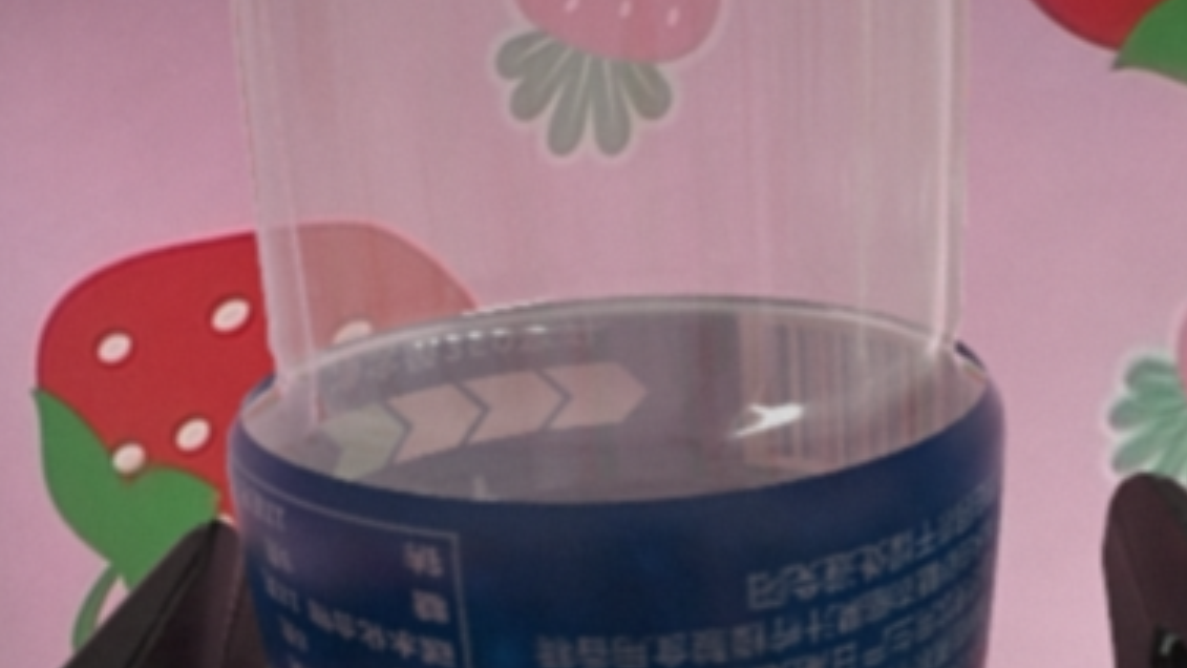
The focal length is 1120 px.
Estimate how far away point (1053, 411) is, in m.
0.34
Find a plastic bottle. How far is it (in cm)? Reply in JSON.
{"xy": [495, 285], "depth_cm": 6.7}
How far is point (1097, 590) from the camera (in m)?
0.34
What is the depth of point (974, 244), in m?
0.34
